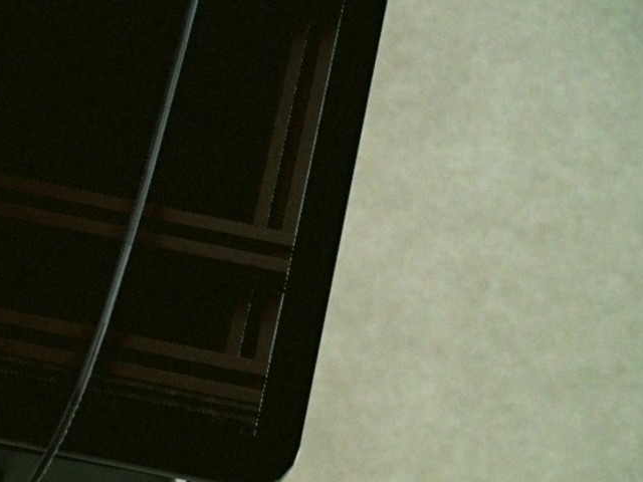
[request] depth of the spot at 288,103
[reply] approximately 104.4 centimeters
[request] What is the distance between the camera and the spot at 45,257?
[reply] approximately 102.2 centimeters
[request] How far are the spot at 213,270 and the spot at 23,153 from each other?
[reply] approximately 11.0 centimeters
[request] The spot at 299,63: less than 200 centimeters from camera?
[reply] yes
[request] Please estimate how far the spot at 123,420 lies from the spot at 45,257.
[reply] approximately 8.3 centimeters
